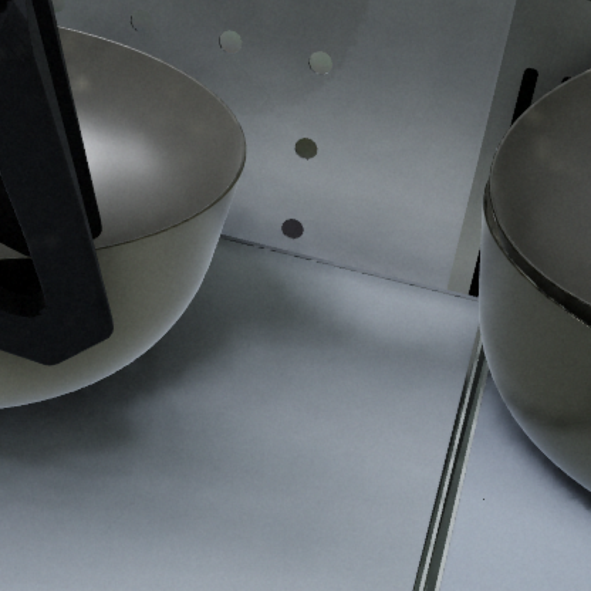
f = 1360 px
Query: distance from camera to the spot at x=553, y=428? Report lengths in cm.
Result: about 27.4 cm
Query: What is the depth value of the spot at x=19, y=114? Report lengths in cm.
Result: about 19.6 cm
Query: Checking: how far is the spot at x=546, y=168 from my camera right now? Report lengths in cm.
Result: about 32.4 cm
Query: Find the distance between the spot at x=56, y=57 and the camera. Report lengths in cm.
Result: about 24.5 cm
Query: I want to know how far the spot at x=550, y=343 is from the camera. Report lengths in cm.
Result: about 26.5 cm
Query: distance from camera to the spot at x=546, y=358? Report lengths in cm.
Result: about 26.7 cm
